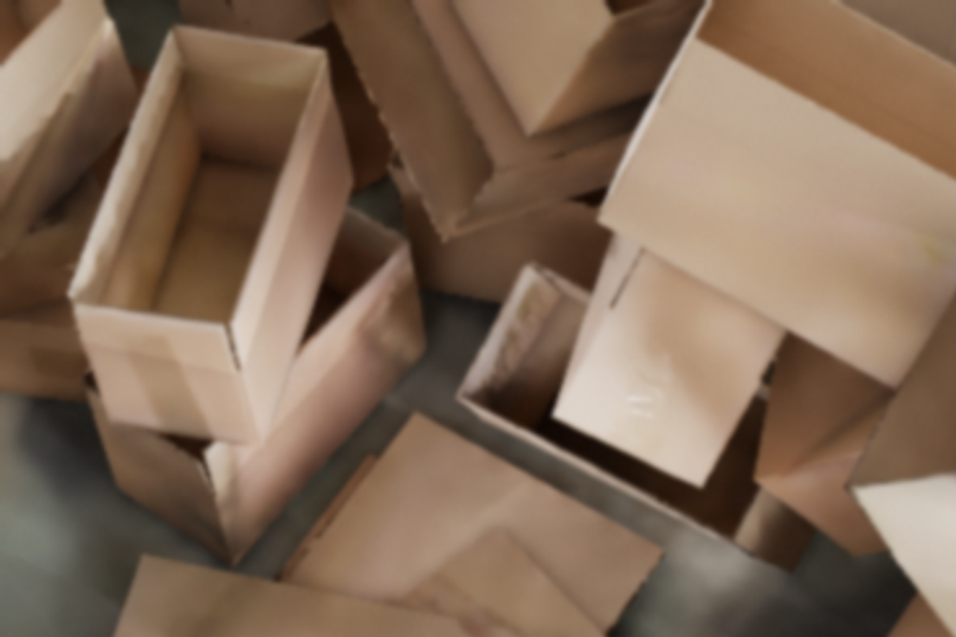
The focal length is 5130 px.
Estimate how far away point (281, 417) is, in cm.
416.7
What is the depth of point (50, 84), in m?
4.018
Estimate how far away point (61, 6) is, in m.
3.975
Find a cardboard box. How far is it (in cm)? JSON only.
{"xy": [744, 126], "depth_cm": 370.7}
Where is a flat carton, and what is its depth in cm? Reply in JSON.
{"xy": [419, 518], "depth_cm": 423.9}
